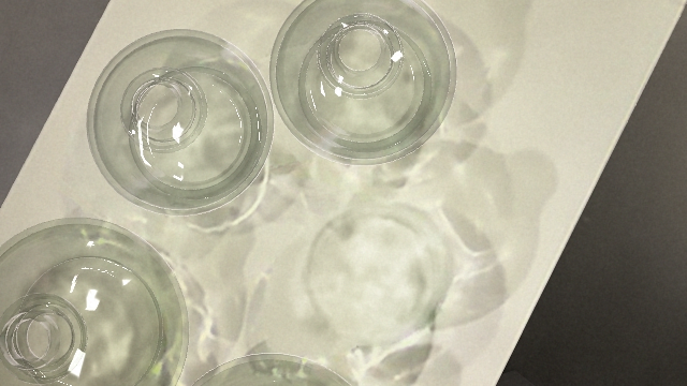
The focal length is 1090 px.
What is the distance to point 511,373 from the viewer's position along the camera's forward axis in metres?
1.600

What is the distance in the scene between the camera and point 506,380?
1.548m
